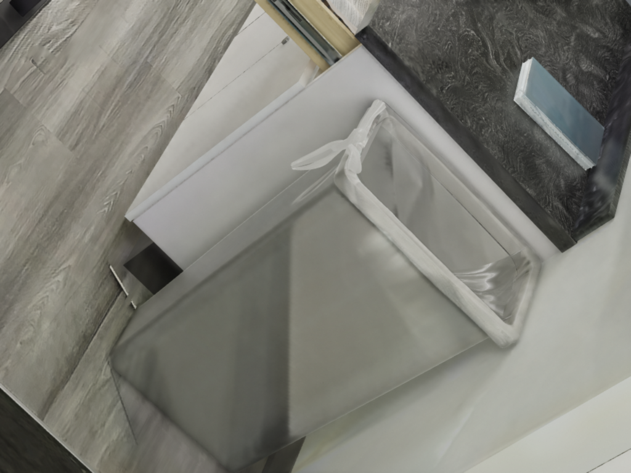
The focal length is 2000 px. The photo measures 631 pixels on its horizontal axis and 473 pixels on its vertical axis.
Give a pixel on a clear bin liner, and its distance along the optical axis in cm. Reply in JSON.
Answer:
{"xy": [428, 196], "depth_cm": 402.3}

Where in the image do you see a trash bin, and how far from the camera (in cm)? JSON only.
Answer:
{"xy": [301, 311], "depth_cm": 395.7}

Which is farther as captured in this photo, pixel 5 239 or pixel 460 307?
pixel 5 239

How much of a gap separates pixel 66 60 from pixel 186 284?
0.76 m

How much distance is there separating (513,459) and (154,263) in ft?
3.65

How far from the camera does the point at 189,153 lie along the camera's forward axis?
427.8 centimetres

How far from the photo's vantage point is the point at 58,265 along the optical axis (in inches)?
166.23

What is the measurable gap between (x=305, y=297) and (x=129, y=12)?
1226 mm

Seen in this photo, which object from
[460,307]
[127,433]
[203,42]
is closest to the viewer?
[460,307]

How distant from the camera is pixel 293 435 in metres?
4.17

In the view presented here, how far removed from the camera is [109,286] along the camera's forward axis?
430.4cm

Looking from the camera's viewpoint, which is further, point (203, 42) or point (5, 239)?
point (203, 42)

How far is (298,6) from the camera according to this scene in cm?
393.5

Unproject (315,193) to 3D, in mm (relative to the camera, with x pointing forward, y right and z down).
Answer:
(3842, -1, -83)

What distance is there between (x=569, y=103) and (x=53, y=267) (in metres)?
1.14

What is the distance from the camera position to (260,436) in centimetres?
419.3

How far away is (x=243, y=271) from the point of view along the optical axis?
393.4 centimetres

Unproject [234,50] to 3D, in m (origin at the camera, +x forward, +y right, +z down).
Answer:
(4.811, -0.195, -0.446)

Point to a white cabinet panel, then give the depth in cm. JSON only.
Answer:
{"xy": [253, 86], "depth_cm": 429.9}

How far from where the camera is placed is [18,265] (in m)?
4.13
